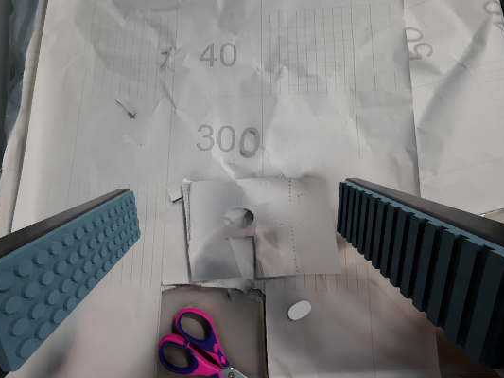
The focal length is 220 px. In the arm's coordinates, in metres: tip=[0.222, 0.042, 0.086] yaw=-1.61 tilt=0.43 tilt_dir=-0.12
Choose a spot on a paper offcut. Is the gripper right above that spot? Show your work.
Paper offcut: pixel (300, 216)
Where the gripper would land: (233, 216)
Gap right in the picture ≈ 0.067 m
Gap up in the picture ≈ -0.002 m
Picture right, in the arm's axes = (cos(yaw), sin(yaw)) = (cos(-1.61), sin(-1.61)) = (-0.039, -0.999)
Picture up, in the arm's axes = (-sin(yaw), cos(yaw)) = (0.999, -0.039)
Move = gap right × picture right + gap up × picture up = 0.067 × (-0.039, -0.999) + (-0.002) × (0.999, -0.039) = (-0.005, -0.067) m
Goal = tip + move = (0.222, 0.042) + (-0.005, -0.067) = (0.217, -0.025) m
Distance to move = √((-0.005)² + (-0.067)²) = 0.067 m
Lined up (within 0.02 m)? 0.067 ≥ 0.02, so no
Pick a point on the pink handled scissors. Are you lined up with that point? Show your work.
Pink handled scissors: pixel (212, 350)
Where the gripper would land: (233, 216)
Gap right in the picture ≈ -0.024 m
Gap up in the picture ≈ -0.119 m
Picture right, in the arm's axes = (cos(yaw), sin(yaw)) = (cos(-1.61), sin(-1.61)) = (-0.039, -0.999)
Picture up, in the arm's axes = (-sin(yaw), cos(yaw)) = (0.999, -0.039)
Move = gap right × picture right + gap up × picture up = -0.024 × (-0.039, -0.999) + (-0.119) × (0.999, -0.039) = (-0.118, 0.029) m
Goal = tip + move = (0.222, 0.042) + (-0.118, 0.029) = (0.104, 0.071) m
Distance to move = √((-0.118)² + 0.029²) = 0.122 m
Lined up (within 0.02 m)? 0.122 ≥ 0.02, so no
